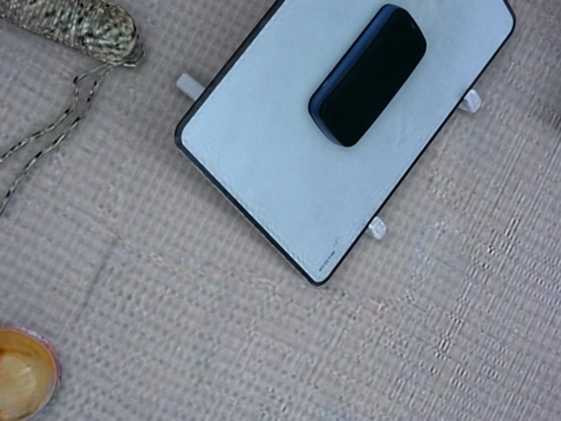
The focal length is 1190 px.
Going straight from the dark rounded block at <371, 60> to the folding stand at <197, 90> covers 17.1 cm.
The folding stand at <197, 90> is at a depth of 100.6 cm.
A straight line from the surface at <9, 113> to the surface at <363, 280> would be 33.2 cm long.
